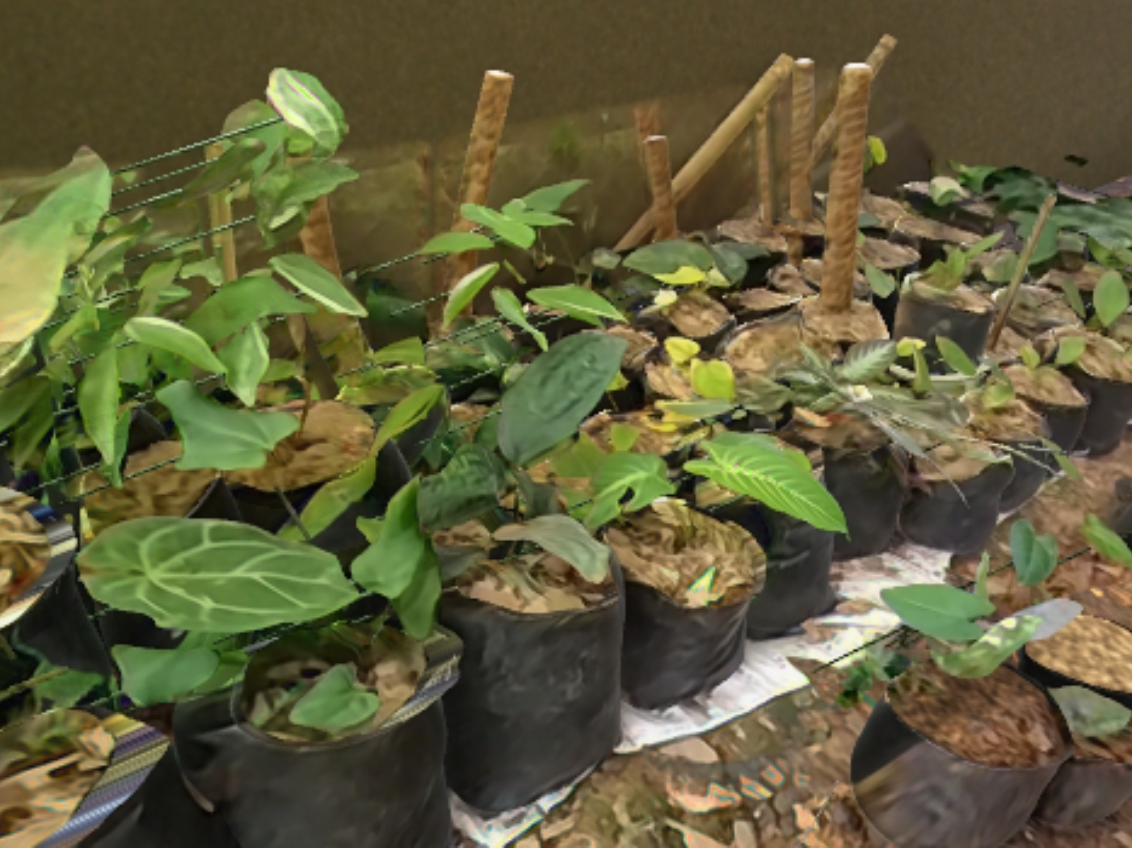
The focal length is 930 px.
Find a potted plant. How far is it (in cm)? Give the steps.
Location: (932, 766)
Edges: (853, 746), (1039, 683)
Apparent size = √((1039 − 853)² + (746 − 683)²) = 196 px
Actual size ≈ 14.0 cm
Distance = focal length × actual size ÷ apparent size = 930 × 14.0 ÷ 196 = 66.4 cm
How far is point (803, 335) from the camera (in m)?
1.09
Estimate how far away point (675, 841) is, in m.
0.65
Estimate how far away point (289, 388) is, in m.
0.99
